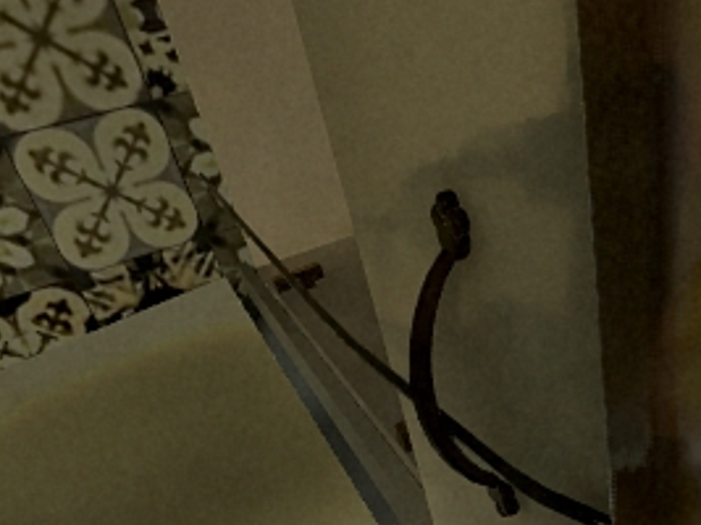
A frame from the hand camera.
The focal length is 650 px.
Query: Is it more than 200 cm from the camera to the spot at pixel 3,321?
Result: No.
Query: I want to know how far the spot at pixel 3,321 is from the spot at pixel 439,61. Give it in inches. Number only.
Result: 39.5
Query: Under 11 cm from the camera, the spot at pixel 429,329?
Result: No.
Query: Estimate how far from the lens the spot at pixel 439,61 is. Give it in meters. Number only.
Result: 0.185
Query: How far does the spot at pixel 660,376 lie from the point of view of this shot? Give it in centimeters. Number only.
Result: 11.3
